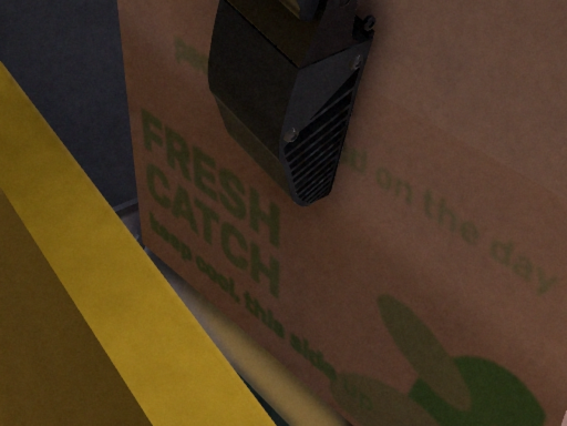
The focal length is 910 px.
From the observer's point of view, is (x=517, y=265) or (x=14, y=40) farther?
(x=14, y=40)

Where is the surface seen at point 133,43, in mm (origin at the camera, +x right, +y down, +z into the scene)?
(-48, -54, 291)

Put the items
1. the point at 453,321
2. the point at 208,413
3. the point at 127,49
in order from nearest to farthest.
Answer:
the point at 208,413, the point at 453,321, the point at 127,49

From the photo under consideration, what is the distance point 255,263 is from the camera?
29.3 centimetres

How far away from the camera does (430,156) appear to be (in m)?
0.209

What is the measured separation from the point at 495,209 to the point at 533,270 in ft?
0.051

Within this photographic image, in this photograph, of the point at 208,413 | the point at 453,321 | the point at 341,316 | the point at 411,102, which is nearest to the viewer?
the point at 208,413

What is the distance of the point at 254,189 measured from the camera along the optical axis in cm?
27.4

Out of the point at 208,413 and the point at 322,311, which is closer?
the point at 208,413

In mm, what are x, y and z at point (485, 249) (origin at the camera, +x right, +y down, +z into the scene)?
(46, 8, 208)

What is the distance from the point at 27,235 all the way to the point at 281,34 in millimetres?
67

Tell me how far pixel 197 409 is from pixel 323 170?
0.349 ft

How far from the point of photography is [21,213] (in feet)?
0.541

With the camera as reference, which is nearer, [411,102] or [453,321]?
[411,102]

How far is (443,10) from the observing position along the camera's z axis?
18.7cm

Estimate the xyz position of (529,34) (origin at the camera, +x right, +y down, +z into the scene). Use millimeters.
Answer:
(47, -34, 174)

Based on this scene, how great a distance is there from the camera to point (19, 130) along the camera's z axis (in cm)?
18.3

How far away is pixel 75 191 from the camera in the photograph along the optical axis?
0.558ft

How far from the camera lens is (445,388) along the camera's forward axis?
243 mm

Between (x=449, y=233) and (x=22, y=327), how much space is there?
0.099 metres

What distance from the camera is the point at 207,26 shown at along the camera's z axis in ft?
0.837

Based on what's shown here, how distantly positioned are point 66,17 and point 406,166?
1.224 feet

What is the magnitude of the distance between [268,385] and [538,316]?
0.132m
